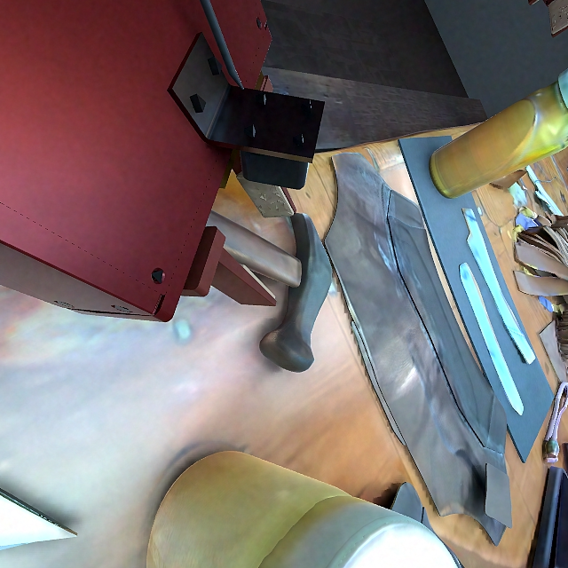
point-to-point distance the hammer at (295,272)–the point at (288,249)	3.3 cm
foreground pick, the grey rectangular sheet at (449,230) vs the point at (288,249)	the point at (288,249)
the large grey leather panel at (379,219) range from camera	28.6 cm
